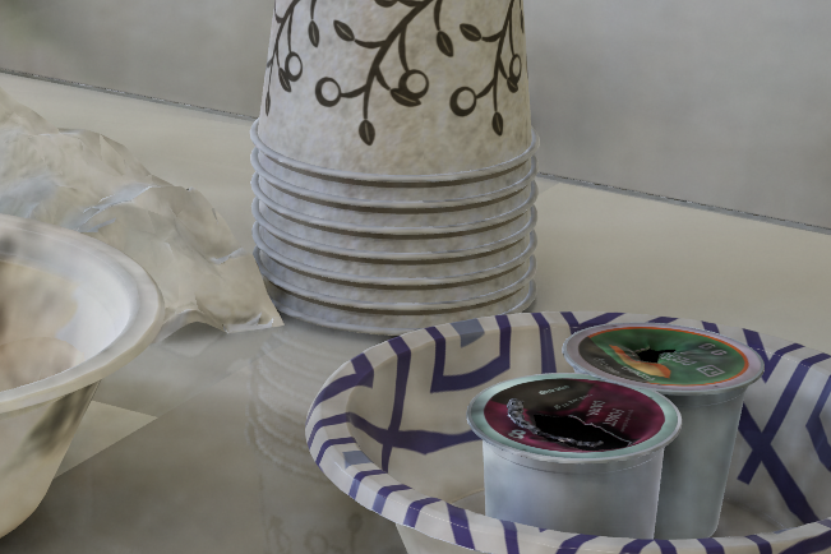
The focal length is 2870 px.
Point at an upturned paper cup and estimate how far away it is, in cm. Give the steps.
Pixel: (358, 84)
Edge pixels: (269, 38), (525, 38)
Size in the image = 525 - 269 = 256 px
Actual size ≈ 7.6 cm
Distance from the camera = focal length · actual size / size in the image = 2870 · 7.6 / 256 = 85.2 cm
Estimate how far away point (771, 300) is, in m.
0.890
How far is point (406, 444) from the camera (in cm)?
73.0
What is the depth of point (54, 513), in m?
0.735
